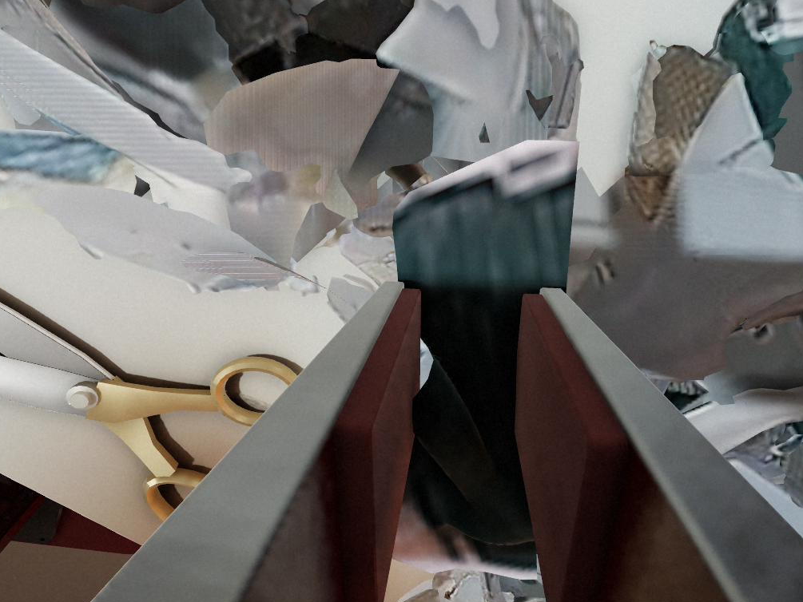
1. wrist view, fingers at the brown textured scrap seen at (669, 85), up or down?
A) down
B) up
B
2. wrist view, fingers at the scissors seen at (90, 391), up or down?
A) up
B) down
B
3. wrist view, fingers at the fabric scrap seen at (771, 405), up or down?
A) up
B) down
B
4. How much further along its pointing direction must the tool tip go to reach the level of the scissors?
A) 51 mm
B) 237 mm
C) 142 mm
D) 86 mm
D
